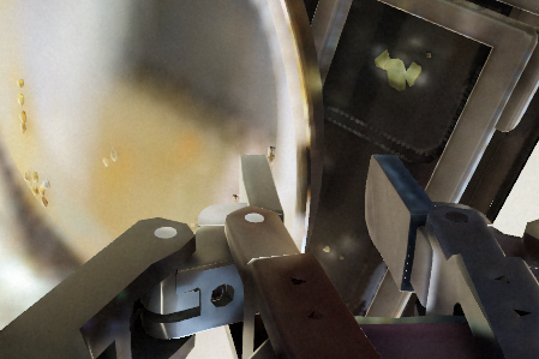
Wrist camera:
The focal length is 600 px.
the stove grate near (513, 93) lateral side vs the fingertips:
right
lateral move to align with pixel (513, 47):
0.057 metres right
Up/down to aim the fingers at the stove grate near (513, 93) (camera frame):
up
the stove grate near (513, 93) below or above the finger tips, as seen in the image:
above
